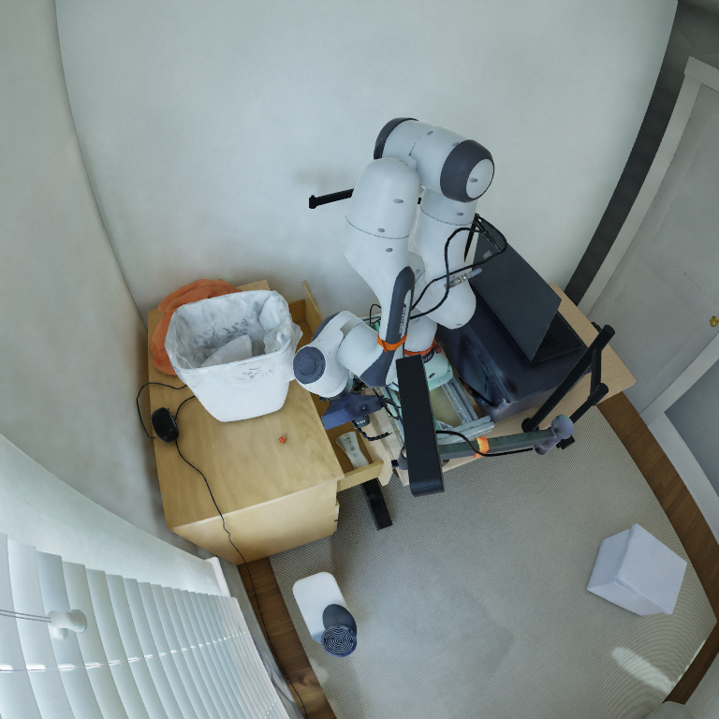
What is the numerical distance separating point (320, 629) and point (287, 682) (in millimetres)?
350

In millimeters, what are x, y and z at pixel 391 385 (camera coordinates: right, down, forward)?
(92, 73, 1017)

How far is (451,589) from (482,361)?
104.1 cm

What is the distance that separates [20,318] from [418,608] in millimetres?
1608

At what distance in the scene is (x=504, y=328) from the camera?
39.09 inches

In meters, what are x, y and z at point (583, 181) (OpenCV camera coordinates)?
(1.254, -0.997, 1.560)

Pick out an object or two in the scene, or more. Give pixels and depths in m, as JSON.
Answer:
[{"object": "waste bin bag", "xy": [263, 321], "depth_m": 0.841}, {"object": "white remote control", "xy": [354, 451], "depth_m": 1.104}, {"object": "box", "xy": [614, 544], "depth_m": 1.286}, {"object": "white waste bin", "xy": [268, 394], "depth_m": 0.835}]

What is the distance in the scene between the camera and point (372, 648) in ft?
3.690

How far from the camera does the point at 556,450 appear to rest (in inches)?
69.34

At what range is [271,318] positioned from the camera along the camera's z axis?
0.833 meters

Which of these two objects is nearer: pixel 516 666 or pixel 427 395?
pixel 427 395

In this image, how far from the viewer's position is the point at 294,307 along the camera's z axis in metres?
1.413

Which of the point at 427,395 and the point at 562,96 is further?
the point at 562,96

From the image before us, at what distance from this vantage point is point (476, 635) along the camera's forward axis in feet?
3.811

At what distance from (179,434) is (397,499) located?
105.0 cm

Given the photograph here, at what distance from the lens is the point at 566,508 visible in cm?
154.4

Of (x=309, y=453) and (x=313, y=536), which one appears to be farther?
(x=313, y=536)

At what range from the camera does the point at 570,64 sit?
3.188 ft
